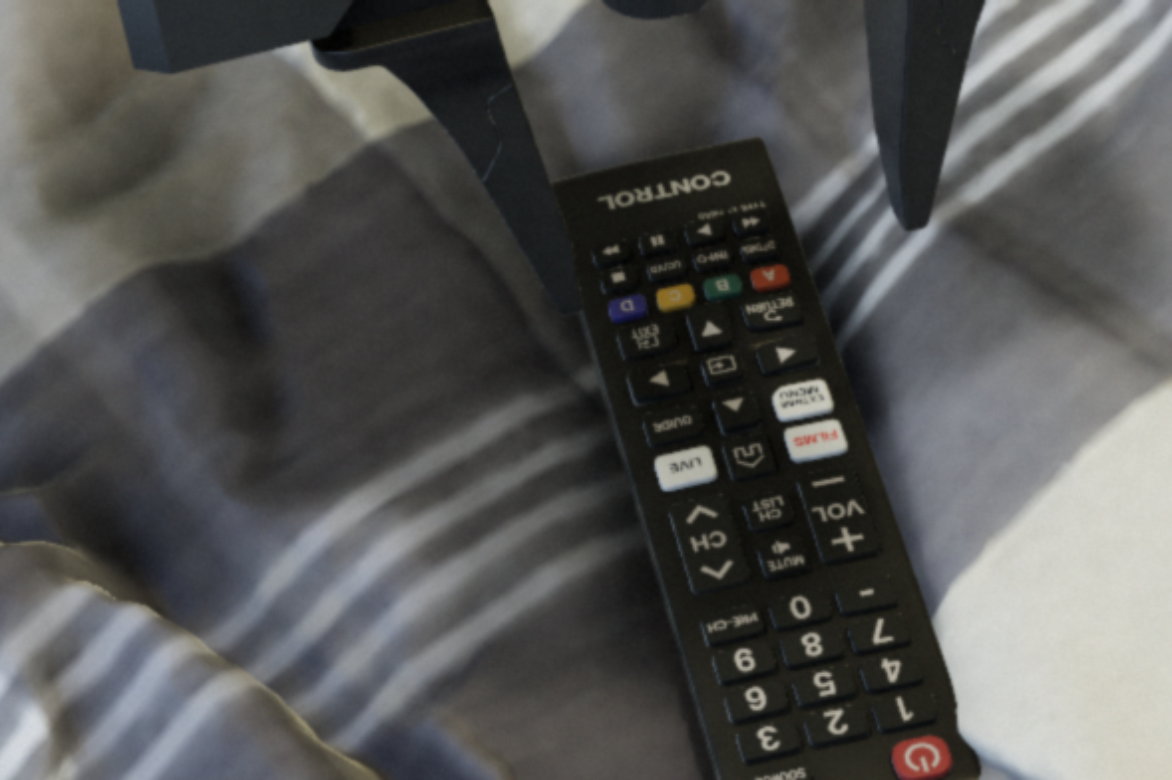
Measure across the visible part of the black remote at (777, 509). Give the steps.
Actual size ≈ 4.3 cm
Opposite edges: (648, 548), (881, 478)
Size in pixels = √((881 − 648)² + (548 − 478)²) = 243 px
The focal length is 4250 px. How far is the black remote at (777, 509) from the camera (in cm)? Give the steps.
Depth = focal length × actual size ÷ size in pixels = 4250 × 4.3 ÷ 243 = 75.2 cm
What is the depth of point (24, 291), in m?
0.775
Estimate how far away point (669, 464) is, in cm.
75.5
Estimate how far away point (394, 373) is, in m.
0.772
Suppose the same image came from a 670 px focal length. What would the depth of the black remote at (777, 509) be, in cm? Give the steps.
Depth = focal length × actual size ÷ size in pixels = 670 × 4.3 ÷ 243 = 11.9 cm
